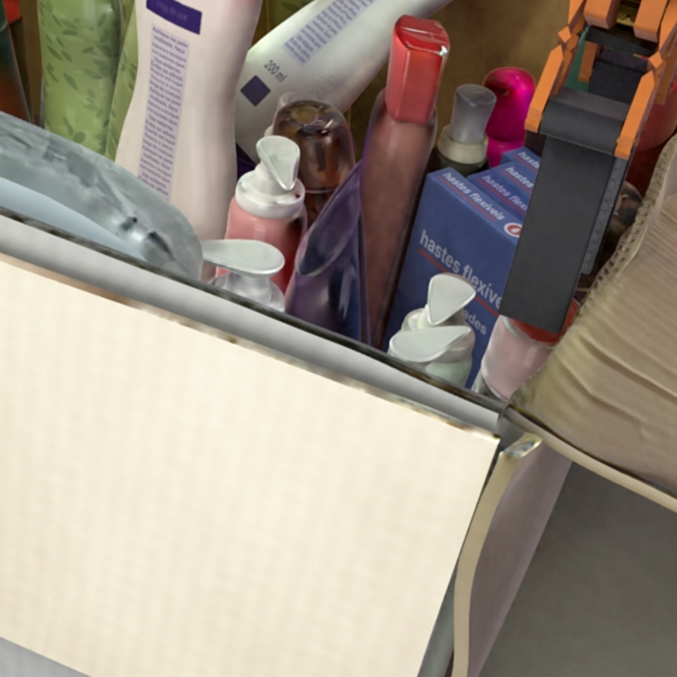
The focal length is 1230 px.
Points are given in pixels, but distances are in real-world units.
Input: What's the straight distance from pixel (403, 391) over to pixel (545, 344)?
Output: 90 millimetres
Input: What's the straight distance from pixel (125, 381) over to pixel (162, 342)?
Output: 22 millimetres
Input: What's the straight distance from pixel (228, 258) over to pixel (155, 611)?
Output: 128 millimetres
